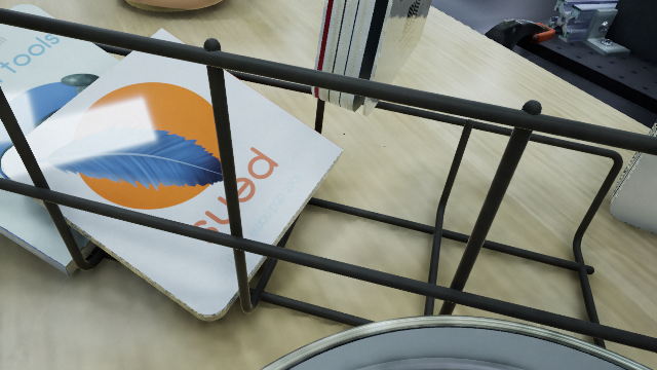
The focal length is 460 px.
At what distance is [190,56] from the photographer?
0.096 m

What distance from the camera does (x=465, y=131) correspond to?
7.82 inches

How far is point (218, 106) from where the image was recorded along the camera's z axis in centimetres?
10.5

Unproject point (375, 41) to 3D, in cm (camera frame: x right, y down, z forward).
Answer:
(1.4, -4.3, 13.7)

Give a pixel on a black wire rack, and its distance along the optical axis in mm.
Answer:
(229, 61), 95 mm

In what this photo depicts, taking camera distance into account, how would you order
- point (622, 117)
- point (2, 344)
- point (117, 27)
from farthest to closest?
1. point (117, 27)
2. point (622, 117)
3. point (2, 344)

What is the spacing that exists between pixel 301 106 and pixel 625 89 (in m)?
0.359

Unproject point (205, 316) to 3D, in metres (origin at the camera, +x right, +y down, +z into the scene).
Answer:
(-0.043, 0.046, 0.159)

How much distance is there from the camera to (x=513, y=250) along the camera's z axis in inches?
8.21

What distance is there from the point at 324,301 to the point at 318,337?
16 mm

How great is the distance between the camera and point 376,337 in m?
0.076

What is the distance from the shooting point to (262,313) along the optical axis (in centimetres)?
17.6

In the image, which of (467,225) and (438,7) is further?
(438,7)

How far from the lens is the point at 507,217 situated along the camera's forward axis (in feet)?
0.762

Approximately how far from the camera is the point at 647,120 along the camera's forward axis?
433 millimetres

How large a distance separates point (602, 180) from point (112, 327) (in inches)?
10.36

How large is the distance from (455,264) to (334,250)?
55mm

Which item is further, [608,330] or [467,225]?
[467,225]
